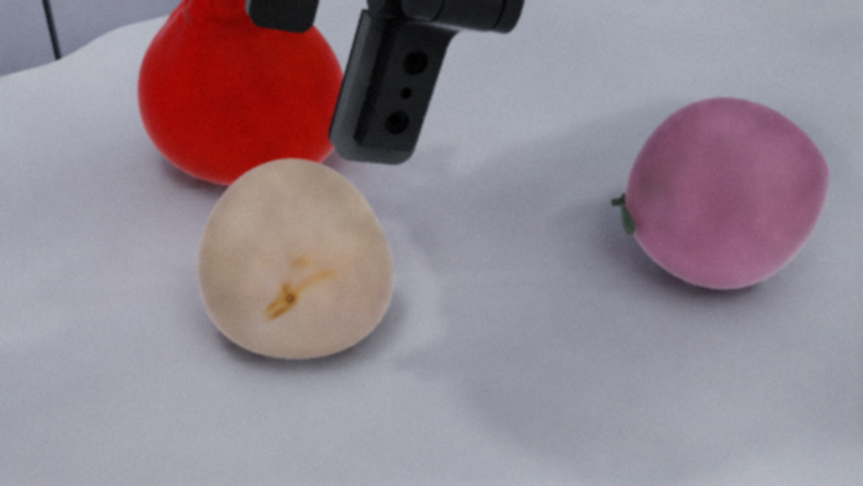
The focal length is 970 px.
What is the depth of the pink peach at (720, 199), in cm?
32.5
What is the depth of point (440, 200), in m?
0.391
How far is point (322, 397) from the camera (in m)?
0.297
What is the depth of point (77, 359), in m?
0.311
